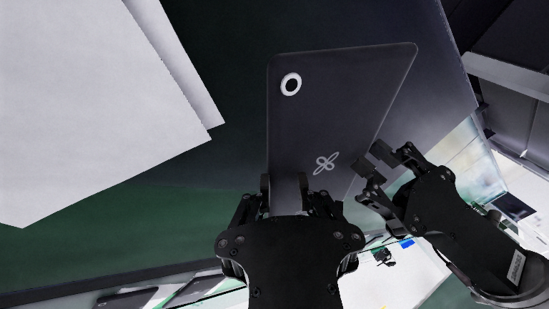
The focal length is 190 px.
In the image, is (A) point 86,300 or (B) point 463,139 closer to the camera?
(A) point 86,300

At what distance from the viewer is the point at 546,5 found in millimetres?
427

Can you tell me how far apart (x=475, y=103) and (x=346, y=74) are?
0.551 metres

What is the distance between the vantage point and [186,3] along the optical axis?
5.70 inches

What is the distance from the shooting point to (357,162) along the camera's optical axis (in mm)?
190

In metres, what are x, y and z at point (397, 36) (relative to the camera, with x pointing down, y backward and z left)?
(-0.152, -0.241, -0.159)

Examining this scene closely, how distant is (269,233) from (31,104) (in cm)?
13.7

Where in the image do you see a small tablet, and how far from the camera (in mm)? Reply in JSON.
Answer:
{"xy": [191, 290], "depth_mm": 573}

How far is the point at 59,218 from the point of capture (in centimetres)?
23.8

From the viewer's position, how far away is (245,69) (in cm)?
19.4

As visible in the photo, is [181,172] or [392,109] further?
[392,109]

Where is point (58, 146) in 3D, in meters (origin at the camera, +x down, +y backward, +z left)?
(-0.005, -0.104, 0.120)

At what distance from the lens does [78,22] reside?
0.078 m

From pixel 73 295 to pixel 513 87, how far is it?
3.599 feet

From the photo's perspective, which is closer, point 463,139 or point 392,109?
point 392,109

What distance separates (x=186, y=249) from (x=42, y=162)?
374mm

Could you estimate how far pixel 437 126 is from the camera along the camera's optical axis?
45.5 centimetres

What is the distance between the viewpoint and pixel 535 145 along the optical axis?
85.8cm
